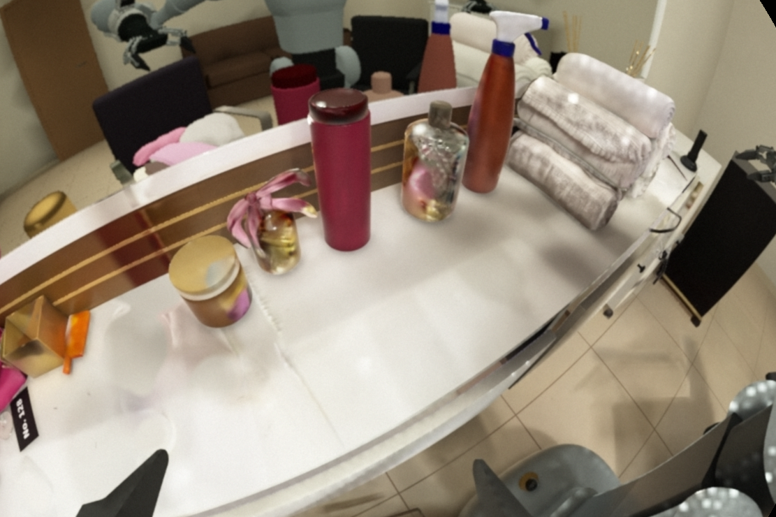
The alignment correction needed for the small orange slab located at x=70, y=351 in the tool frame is 346mm to the left and 132mm down.
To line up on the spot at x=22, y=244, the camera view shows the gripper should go up.
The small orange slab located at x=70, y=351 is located 417mm from the end effector's fingertips.
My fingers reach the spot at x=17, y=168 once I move 328mm to the left, 103mm up and 168mm forward.
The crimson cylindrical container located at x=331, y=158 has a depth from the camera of 321mm.
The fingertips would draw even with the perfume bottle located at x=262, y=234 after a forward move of 266mm.
